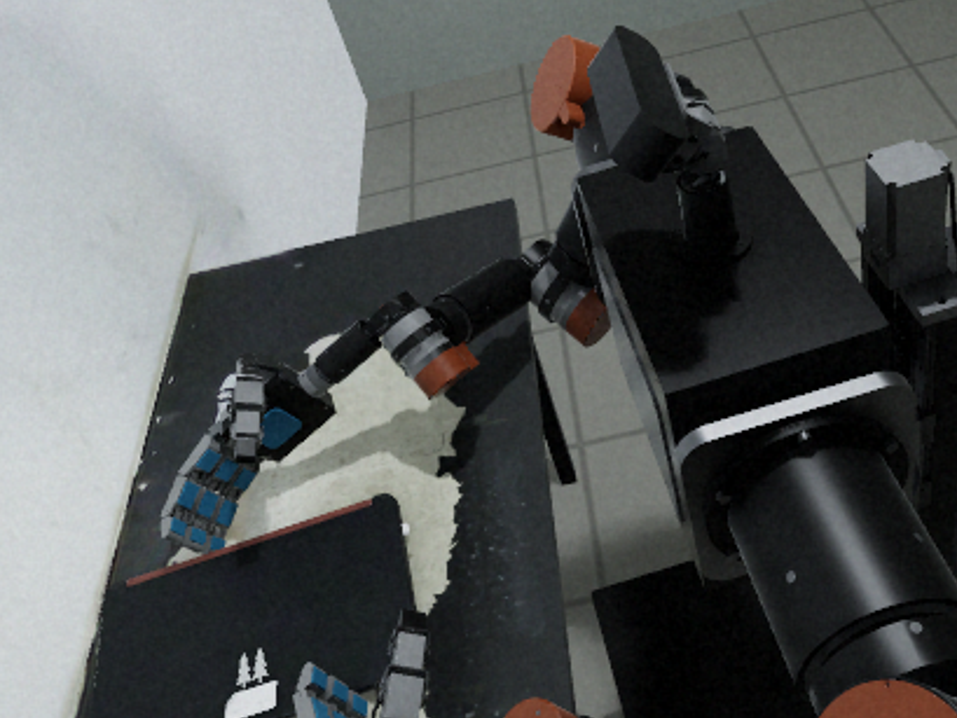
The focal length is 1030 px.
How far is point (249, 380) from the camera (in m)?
1.302
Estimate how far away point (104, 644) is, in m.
1.279
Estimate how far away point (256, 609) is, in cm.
126.9
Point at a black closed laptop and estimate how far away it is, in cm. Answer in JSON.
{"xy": [209, 632], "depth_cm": 125.8}
